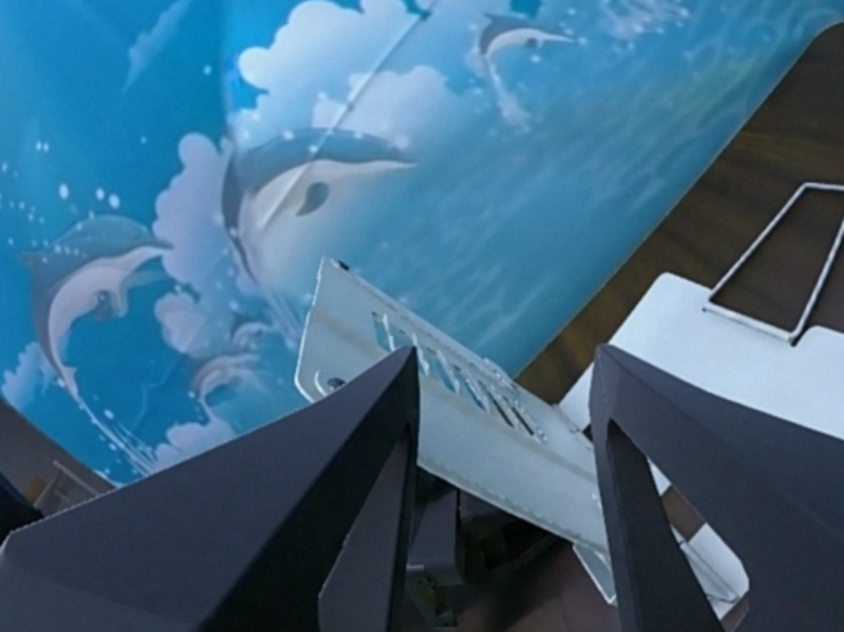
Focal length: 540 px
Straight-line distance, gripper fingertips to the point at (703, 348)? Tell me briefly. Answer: The fingertips are 231 millimetres from the point at (703, 348).
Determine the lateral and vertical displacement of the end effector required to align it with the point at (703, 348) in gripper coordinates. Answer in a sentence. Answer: It's 125 millimetres right and 105 millimetres down in the gripper's frame.
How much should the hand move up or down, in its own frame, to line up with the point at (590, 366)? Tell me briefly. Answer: Go 160 millimetres down.
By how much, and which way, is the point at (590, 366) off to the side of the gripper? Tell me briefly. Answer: Just about 75 millimetres right.
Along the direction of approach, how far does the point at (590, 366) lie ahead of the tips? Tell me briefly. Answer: It's 226 millimetres.
